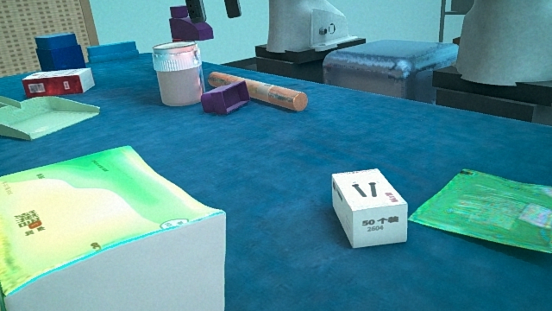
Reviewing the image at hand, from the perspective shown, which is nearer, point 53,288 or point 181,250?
point 53,288

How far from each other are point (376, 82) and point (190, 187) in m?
0.47

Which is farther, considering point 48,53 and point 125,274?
point 48,53

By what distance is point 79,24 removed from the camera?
1.53 meters

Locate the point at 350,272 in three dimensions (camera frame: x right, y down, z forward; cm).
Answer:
(4.6, 7.2, 26.3)

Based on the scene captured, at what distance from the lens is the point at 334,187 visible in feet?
1.06

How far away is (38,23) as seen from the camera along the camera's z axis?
1.43m

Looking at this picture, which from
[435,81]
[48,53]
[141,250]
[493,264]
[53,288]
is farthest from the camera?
[48,53]

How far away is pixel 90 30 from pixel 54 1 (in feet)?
0.48

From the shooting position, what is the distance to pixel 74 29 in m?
1.52

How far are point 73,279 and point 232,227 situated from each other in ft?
0.52

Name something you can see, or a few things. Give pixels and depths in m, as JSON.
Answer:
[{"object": "small white box", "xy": [357, 199], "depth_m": 0.288}, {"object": "light green dustpan", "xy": [64, 115], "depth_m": 0.657}, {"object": "blue block", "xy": [122, 52], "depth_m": 1.144}, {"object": "green packet", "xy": [485, 207], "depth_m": 0.303}, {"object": "brown wooden rod", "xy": [282, 98], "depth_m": 0.589}, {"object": "purple block", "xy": [235, 94], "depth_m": 0.638}]

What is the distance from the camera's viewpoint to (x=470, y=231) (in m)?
0.29

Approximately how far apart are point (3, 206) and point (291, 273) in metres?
0.17

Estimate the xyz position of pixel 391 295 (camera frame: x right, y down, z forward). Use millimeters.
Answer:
(65, 80, 242)

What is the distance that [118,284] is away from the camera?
0.18 m

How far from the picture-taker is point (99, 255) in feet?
0.58

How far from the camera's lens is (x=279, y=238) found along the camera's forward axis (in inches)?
11.97
